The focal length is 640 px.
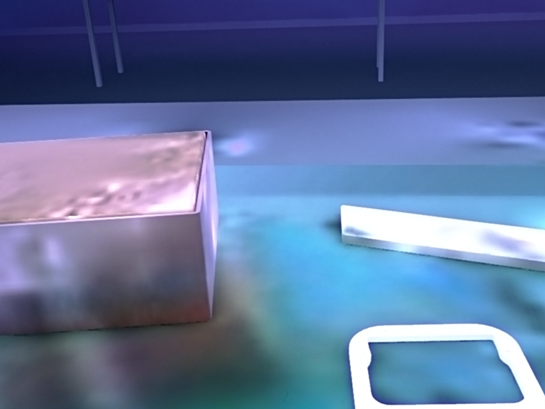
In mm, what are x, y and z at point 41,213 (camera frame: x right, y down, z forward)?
(-127, 5, 354)

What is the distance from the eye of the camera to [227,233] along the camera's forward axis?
48.3 centimetres

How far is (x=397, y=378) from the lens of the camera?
12.73 inches

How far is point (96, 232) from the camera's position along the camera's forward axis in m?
0.35

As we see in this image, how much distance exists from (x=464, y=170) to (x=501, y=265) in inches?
6.75

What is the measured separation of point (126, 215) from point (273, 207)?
0.618ft

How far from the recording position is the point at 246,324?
0.37 metres

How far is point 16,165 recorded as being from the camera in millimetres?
430

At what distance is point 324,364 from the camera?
1.102 feet

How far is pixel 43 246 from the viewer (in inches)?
13.89

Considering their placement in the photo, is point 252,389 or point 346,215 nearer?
point 252,389

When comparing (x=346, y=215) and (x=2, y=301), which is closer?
(x=2, y=301)

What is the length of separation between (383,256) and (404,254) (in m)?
0.01

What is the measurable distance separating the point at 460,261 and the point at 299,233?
0.387ft

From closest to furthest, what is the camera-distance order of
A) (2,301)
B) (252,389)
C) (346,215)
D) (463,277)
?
(252,389) → (2,301) → (463,277) → (346,215)

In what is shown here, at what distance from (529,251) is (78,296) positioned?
28.4 centimetres

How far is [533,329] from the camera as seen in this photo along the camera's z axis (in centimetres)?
35.4

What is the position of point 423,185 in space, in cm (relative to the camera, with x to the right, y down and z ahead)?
(12.9, -1.6, 54.8)

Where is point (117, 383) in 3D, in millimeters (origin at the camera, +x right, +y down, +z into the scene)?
(-80, 92, 331)

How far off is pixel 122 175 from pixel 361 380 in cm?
19.3

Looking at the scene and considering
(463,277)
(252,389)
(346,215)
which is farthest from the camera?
(346,215)

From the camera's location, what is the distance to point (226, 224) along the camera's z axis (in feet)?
1.63

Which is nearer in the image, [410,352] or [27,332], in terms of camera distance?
[410,352]
